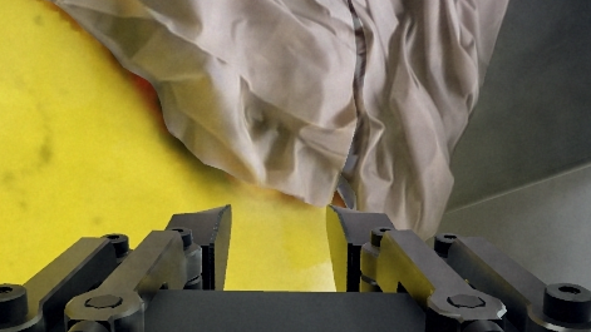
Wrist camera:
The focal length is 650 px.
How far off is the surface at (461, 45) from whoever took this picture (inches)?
About 17.6 in
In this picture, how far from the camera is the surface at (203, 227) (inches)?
About 6.2 in
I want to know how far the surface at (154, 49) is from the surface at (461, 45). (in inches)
About 8.7 in
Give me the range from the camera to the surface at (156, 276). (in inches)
About 4.3 in
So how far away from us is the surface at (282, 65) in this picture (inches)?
About 14.4 in
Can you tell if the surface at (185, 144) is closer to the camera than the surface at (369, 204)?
Yes
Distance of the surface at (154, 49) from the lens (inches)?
About 12.9 in
